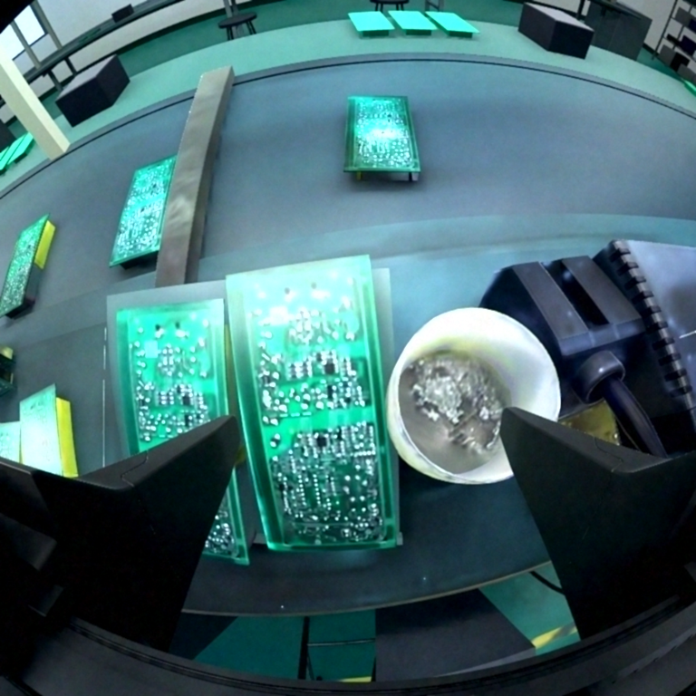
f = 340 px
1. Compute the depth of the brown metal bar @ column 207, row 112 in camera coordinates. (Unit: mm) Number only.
403
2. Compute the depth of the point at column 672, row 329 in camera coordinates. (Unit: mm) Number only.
160
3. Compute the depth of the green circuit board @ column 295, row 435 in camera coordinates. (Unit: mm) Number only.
191
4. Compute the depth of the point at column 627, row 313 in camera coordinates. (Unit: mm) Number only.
180
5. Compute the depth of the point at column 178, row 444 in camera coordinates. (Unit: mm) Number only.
77
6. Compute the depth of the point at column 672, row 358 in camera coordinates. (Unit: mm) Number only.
153
